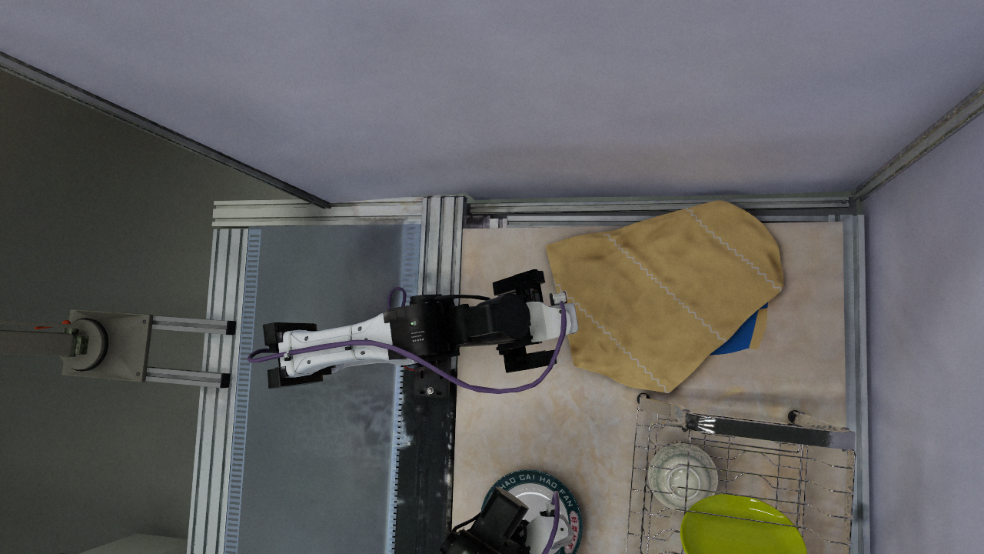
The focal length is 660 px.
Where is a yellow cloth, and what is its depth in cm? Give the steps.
Position in the image: (683, 264)
Edge pixels: (653, 217), (692, 372)
Apparent size = sqrt((692 - 653)^2 + (372 - 217)^2) = 160 px
Actual size: about 29.6 cm
Distance = focal length * actual size / apparent size = 660 * 29.6 / 160 = 122.1 cm
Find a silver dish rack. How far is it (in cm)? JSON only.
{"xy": [808, 433], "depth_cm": 79.1}
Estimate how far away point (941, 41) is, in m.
0.67
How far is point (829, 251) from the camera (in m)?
1.20
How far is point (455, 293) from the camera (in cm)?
135.4
